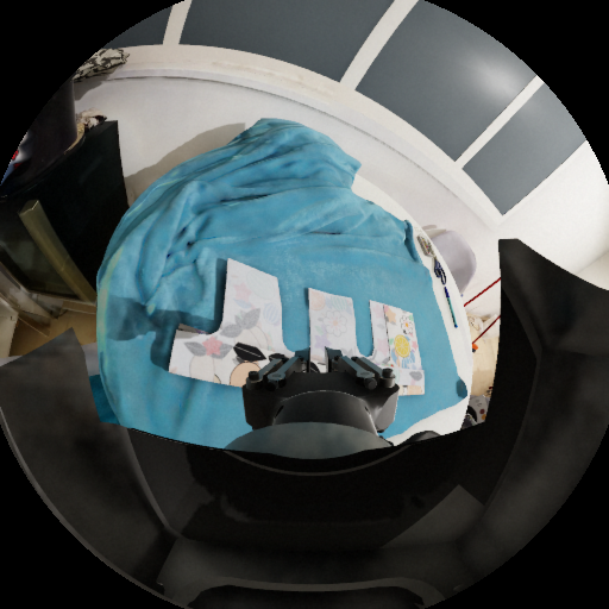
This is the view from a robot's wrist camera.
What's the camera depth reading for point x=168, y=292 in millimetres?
272 mm

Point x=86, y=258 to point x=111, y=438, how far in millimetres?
832 mm

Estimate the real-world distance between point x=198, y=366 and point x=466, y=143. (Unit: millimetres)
1046 mm

